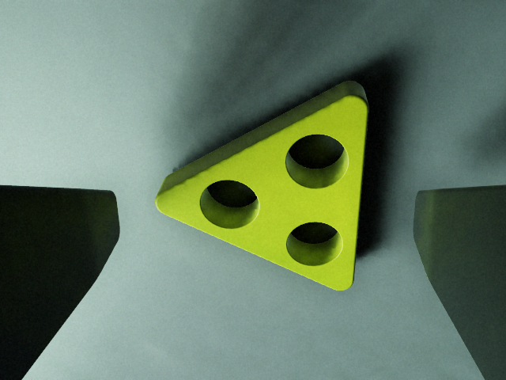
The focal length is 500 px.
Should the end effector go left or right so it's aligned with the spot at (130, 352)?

left

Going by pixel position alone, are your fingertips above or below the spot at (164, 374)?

above

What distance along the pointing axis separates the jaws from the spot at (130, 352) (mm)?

approximately 27 millimetres

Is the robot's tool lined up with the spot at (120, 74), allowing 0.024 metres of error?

no

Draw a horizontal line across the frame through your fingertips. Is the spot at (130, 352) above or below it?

below

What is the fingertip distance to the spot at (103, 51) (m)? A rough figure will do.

approximately 0.05 metres

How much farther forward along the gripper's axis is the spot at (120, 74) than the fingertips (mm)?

approximately 6 millimetres

